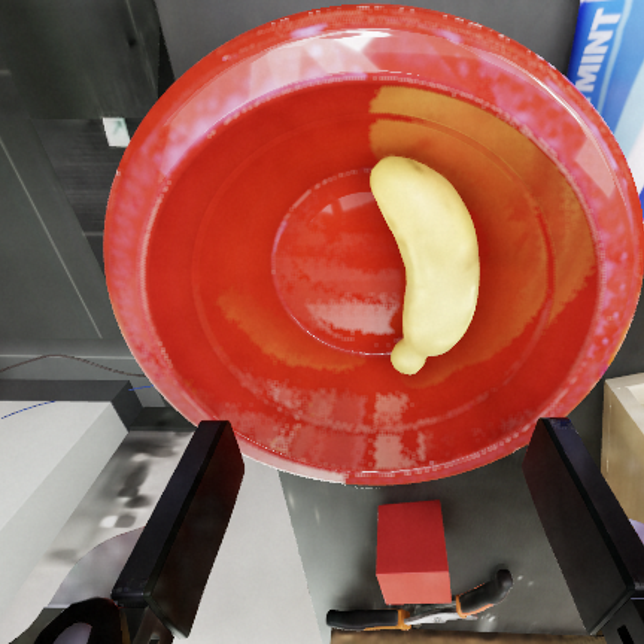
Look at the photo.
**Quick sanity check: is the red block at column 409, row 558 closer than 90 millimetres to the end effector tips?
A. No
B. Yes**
A

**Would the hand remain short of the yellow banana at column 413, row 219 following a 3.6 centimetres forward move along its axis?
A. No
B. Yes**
B

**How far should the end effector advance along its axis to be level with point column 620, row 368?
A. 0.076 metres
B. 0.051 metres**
A

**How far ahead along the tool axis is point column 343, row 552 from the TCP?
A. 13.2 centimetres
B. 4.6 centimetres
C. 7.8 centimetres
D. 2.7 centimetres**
C

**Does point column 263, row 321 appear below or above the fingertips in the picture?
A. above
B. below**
A

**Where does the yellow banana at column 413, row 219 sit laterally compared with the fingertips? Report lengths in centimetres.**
1.2 centimetres to the right

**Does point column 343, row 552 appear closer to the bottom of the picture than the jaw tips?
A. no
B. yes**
B

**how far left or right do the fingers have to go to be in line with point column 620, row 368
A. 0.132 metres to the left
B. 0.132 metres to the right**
B

